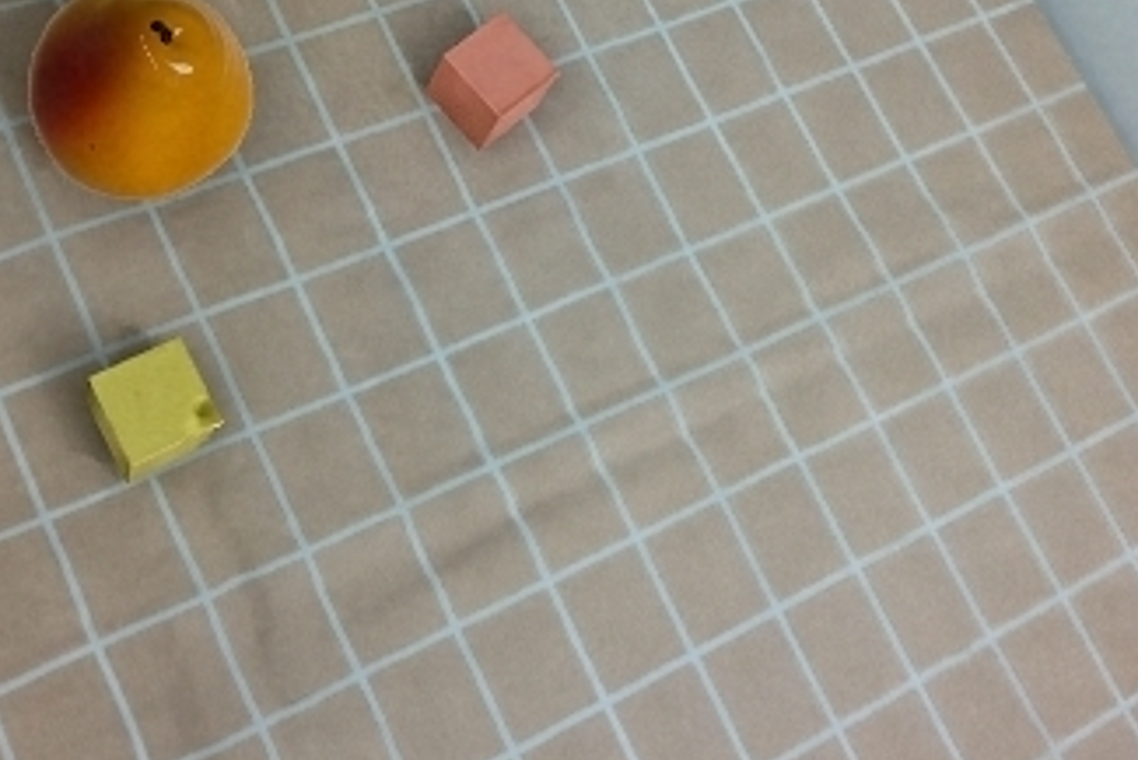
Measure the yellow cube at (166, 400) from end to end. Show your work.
Real size ≈ 4.1 cm
Edge pixels: (102, 433), (202, 383)
Apparent size = sqrt((202 - 102)^2 + (433 - 383)^2) = 112 px
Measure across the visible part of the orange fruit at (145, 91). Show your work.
Real size ≈ 7.8 cm
Edge pixels: (28, 91), (251, 91)
Apparent size = 251 - 28 = 223 px
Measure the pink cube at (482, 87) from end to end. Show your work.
Real size ≈ 4.7 cm
Edge pixels: (448, 118), (532, 42)
Apparent size = sqrt((532 - 448)^2 + (118 - 42)^2) = 113 px
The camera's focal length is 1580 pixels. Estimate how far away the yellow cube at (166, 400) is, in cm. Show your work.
Depth = focal length * real size / apparent size = 1580 * 4.1 / 112 = 57.8 cm
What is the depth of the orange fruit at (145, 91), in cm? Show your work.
Depth = focal length * real size / apparent size = 1580 * 7.8 / 223 = 55.3 cm
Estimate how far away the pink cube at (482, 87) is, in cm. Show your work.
Depth = focal length * real size / apparent size = 1580 * 4.7 / 113 = 65.7 cm
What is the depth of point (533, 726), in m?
0.57
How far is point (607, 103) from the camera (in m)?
0.67
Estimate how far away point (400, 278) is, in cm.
61.7
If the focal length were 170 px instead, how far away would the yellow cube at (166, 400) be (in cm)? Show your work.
Depth = focal length * real size / apparent size = 170 * 4.1 / 112 = 6.2 cm
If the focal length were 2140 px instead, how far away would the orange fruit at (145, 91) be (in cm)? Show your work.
Depth = focal length * real size / apparent size = 2140 * 7.8 / 223 = 74.9 cm
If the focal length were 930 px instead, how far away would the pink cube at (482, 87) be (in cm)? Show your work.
Depth = focal length * real size / apparent size = 930 * 4.7 / 113 = 38.7 cm
